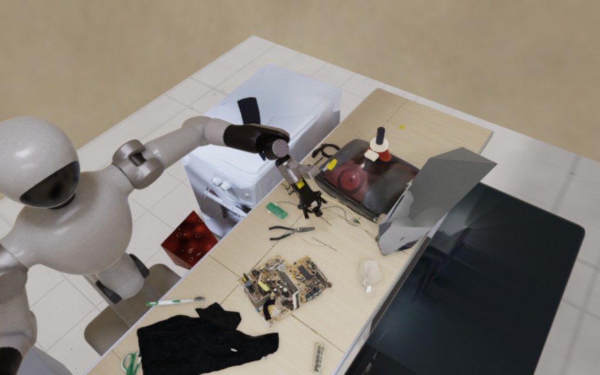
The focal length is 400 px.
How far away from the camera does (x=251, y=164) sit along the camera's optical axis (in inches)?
72.22

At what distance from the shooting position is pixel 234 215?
212.3 cm

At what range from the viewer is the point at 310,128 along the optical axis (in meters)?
2.021

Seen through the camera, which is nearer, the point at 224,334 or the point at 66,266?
the point at 66,266

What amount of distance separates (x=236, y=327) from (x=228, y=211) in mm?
942

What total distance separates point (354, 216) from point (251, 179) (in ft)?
1.720

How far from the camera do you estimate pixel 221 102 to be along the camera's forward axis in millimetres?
2156

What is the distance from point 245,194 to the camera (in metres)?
1.804

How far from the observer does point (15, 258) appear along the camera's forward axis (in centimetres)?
99.3

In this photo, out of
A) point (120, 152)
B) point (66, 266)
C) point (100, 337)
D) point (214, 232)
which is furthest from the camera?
point (214, 232)

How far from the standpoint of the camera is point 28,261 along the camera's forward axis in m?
1.015

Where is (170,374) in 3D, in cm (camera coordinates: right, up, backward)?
(-38.1, -54.9, -117.9)

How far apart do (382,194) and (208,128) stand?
0.657m

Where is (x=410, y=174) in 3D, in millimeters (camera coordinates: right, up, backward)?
(421, 48, -1534)

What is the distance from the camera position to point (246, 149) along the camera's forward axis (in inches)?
51.63

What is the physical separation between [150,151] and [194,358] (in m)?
0.634

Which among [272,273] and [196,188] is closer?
[272,273]
